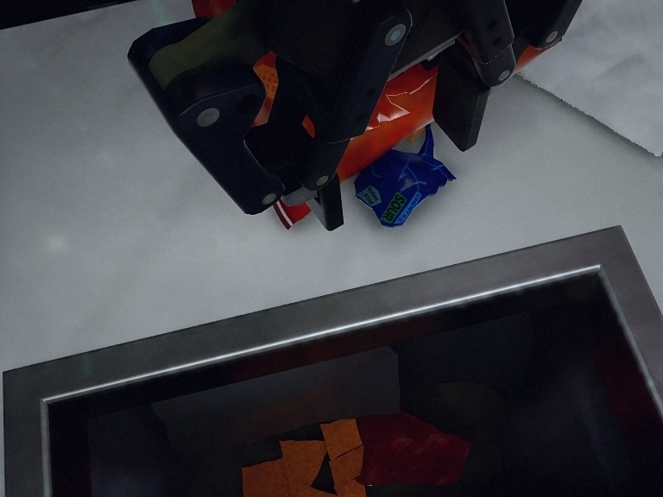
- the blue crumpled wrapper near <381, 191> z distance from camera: 302mm
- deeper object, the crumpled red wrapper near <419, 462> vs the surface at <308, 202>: the crumpled red wrapper near <419, 462>
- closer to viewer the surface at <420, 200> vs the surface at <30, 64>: the surface at <420, 200>
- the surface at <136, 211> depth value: 318mm
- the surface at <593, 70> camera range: 333mm
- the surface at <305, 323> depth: 290mm
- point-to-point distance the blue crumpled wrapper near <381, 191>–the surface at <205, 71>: 163mm
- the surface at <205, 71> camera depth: 149mm
